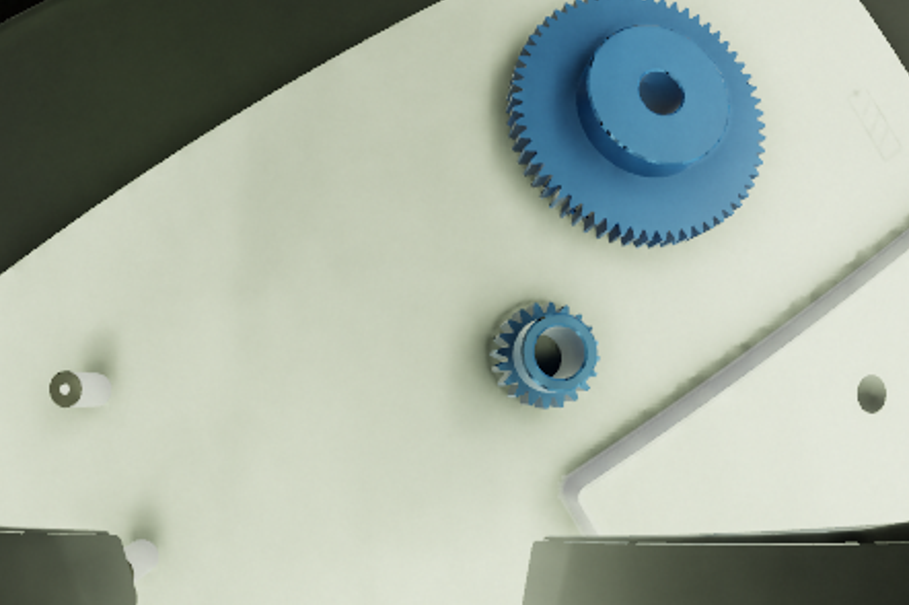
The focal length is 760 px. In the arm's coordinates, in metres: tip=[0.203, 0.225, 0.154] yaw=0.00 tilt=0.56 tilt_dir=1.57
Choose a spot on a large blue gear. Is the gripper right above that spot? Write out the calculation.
Large blue gear: pixel (673, 167)
Where the gripper would land: (352, 491)
Error right in the picture ≈ 0.069 m
Error up in the picture ≈ 0.069 m
Picture right, in the arm's axes = (cos(yaw), sin(yaw)) = (cos(0.00), sin(0.00)) = (1.000, 0.000)
Picture up, in the arm's axes = (-sin(yaw), cos(yaw)) = (0.000, 1.000)
Move = error right · picture right + error up · picture up = 0.069 · (1.000, 0.000) + 0.069 · (0.000, 1.000) = (0.069, 0.069) m
Target = tip + move = (0.203, 0.225) + (0.069, 0.069) = (0.272, 0.294) m
Length of the move = √(0.069² + 0.069²) = 0.098 m
Lined up (within 0.02 m)? 0.098 ≥ 0.02, so no
